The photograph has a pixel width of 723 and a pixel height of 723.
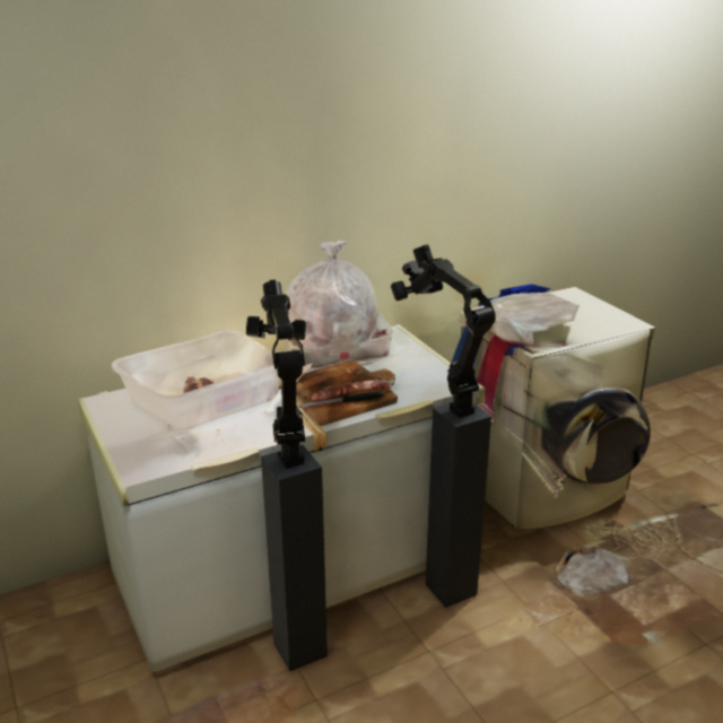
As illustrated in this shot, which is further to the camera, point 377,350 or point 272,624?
point 377,350

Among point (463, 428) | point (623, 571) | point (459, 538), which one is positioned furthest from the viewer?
point (623, 571)

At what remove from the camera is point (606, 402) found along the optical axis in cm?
319.3

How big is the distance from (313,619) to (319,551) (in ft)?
0.905

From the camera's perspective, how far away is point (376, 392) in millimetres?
2823

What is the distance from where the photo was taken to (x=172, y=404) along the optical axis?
8.649ft

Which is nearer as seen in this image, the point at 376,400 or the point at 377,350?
the point at 376,400

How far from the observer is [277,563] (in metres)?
2.679

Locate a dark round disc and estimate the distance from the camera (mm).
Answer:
[625, 438], 3312 mm

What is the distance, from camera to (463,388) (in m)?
2.752

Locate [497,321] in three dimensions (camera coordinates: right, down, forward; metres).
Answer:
(0.511, -0.151, 3.170)

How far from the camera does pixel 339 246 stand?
2989 mm

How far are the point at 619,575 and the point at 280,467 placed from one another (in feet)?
4.892

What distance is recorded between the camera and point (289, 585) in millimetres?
2668

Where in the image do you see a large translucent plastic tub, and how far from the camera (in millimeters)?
(234, 371), 3054 millimeters

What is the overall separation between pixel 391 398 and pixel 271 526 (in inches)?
22.91

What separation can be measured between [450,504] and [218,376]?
3.061 ft

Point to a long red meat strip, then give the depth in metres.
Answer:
(383, 384), 2.877 metres

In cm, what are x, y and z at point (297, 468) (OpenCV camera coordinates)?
(-19.1, 31.9, 252.5)

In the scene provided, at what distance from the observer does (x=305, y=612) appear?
275.2 cm

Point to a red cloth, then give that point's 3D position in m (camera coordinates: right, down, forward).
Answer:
(487, 373), at (0.487, 0.046, 3.264)
